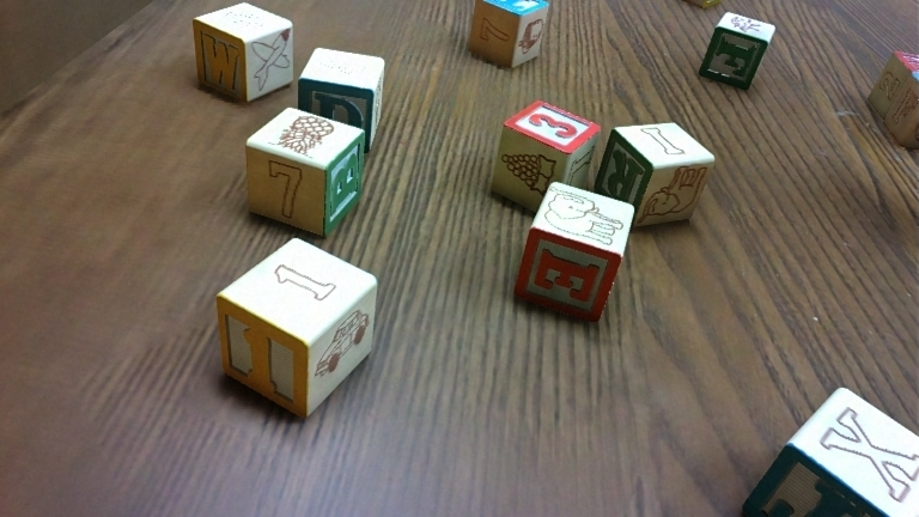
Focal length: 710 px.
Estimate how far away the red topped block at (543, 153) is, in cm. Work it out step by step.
True span ≈ 4.2 cm
Opposite edges: (527, 208), (557, 109)
Span in pixels = √((557 - 527)² + (208 - 109)²) = 103 px
Depth = focal length · true span / span in pixels = 710 · 4.2 / 103 = 29.0 cm
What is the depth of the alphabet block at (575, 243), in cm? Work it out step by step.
True span ≈ 4.1 cm
Opposite edges: (555, 309), (592, 192)
Span in pixels = √((592 - 555)² + (309 - 192)²) = 123 px
Depth = focal length · true span / span in pixels = 710 · 4.1 / 123 = 23.7 cm
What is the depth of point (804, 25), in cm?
52.0
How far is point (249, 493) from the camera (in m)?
0.170
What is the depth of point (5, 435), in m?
0.173
